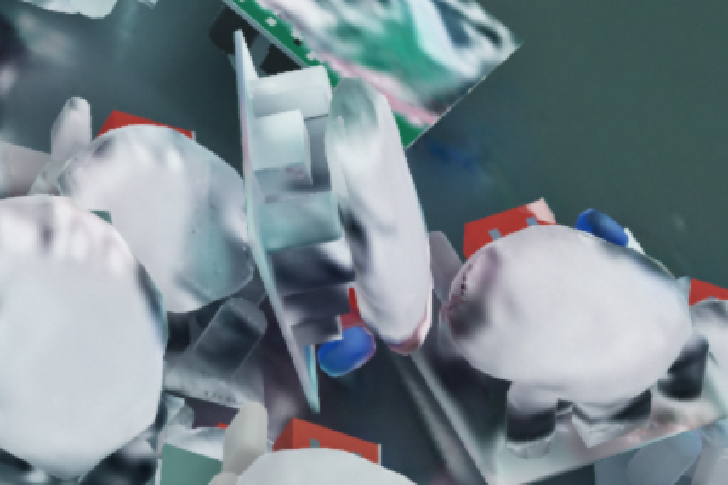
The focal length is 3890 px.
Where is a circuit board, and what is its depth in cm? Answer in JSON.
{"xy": [511, 332], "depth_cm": 61.7}
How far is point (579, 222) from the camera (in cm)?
64.5
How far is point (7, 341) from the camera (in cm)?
54.2
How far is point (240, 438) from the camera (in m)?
0.56
